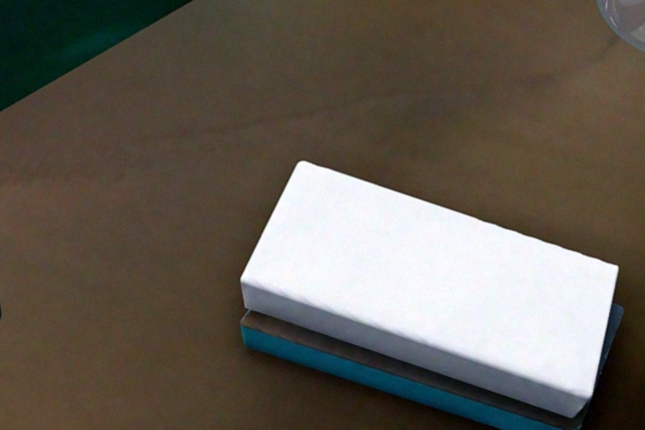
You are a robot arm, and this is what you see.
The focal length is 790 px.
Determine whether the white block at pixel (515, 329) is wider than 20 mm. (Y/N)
Y
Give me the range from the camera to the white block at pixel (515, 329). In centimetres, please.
around 22.7 cm
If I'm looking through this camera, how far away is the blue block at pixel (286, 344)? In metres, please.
around 0.243 m
